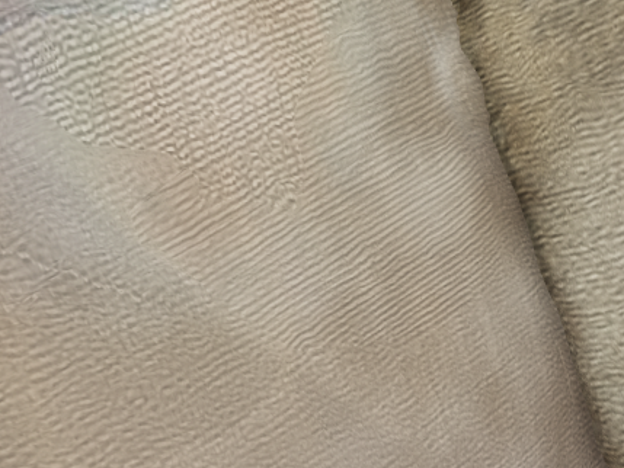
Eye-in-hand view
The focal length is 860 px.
The distance from the camera to the surface at x=553, y=423 is 48.1 cm.
In the real scene, the surface at x=338, y=403 and the surface at x=40, y=305 are separated by 14.8 cm, point to point.
Seen from the camera, the surface at x=541, y=381 lies at a depth of 47.1 cm.
Depth comparison of the surface at x=338, y=403 and the surface at x=40, y=305: the farther is the surface at x=338, y=403.
In this image, the depth of the surface at x=211, y=410 is roughly 34.6 cm.
The photo places the surface at x=162, y=390 at a depth of 33.1 cm.
The direct distance between the surface at x=211, y=410 and the surface at x=162, y=390 works out to 2.6 cm.
